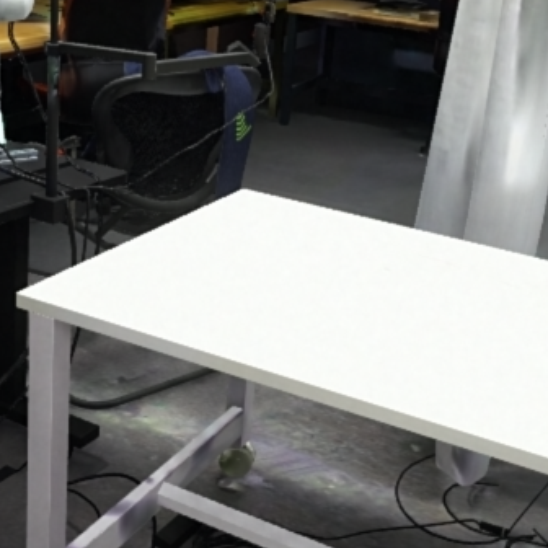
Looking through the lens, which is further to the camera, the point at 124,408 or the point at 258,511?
the point at 124,408

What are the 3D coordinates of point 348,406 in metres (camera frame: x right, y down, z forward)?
(0.107, 0.189, 1.390)

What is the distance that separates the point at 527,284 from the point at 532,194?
372mm

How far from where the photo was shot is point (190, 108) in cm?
263.2

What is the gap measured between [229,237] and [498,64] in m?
0.72

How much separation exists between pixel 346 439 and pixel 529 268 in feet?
3.09

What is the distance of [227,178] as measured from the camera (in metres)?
2.67

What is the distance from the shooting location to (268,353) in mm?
1488

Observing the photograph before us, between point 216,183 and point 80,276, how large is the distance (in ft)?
3.32

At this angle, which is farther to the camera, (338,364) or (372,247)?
(372,247)

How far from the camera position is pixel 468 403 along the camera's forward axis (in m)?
1.39

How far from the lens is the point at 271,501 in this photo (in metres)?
2.39

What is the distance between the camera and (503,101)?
208.5cm

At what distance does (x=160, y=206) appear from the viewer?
2657mm

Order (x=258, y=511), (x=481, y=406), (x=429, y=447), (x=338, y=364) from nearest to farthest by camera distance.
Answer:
(x=481, y=406), (x=338, y=364), (x=258, y=511), (x=429, y=447)

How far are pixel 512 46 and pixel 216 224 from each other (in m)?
0.76

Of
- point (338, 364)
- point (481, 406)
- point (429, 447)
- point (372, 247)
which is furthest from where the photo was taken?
point (429, 447)

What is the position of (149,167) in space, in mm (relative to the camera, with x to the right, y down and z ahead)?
(-347, -299, 2688)

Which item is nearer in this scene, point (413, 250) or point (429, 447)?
point (413, 250)

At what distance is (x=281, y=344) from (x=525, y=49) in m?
0.95

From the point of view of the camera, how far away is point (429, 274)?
184.1 centimetres

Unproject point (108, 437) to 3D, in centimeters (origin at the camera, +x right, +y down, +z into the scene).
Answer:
(-43.0, 42.5, 260.6)

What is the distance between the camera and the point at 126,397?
108.70 inches
